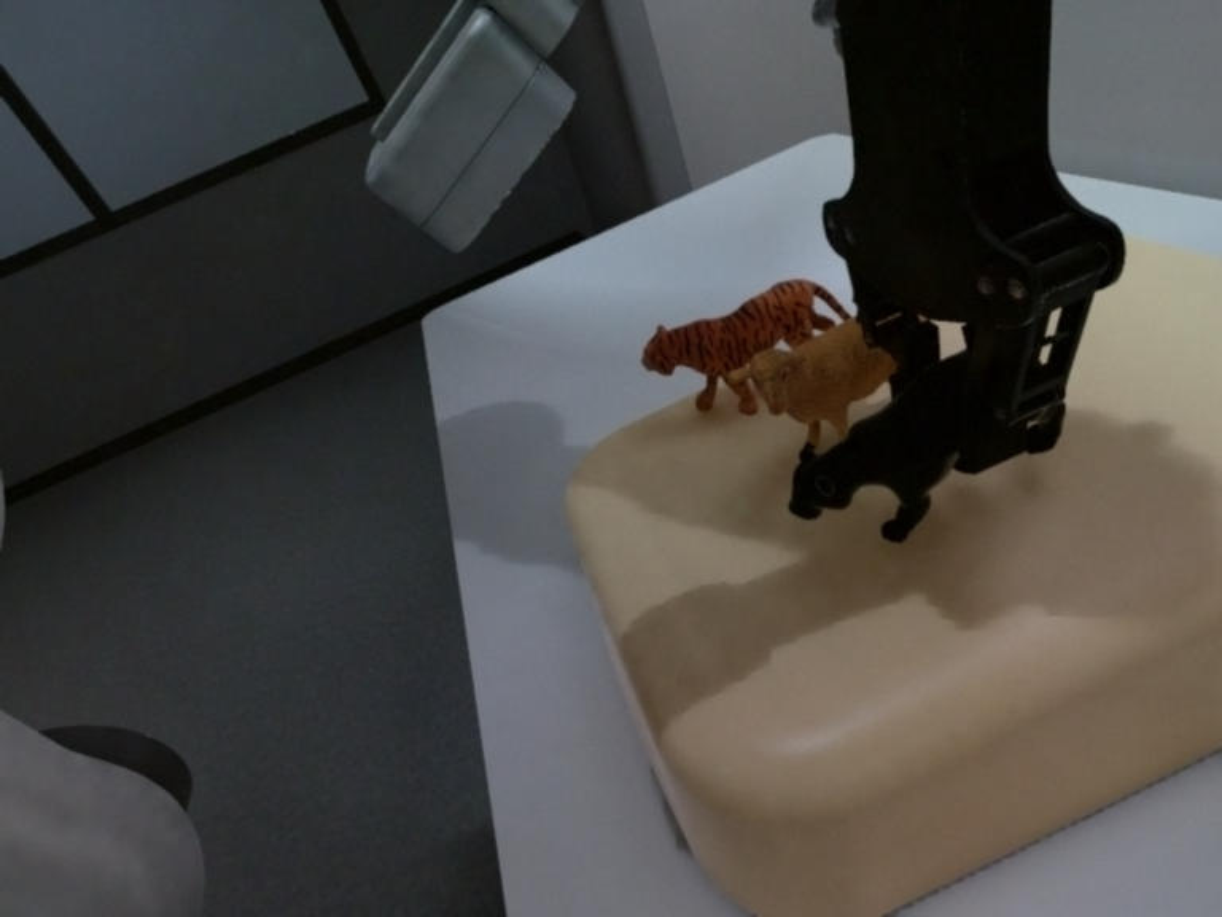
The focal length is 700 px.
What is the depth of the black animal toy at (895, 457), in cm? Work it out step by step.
Actual size ≈ 3.8 cm
Opposite edges: (867, 415), (930, 509)
Apparent size = √((930 − 867)² + (509 − 415)²) = 113 px
Distance from the camera = focal length × actual size ÷ apparent size = 700 × 3.8 ÷ 113 = 23.5 cm
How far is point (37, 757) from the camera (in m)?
0.30
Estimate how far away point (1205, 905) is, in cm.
21.0
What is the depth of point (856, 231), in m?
0.21
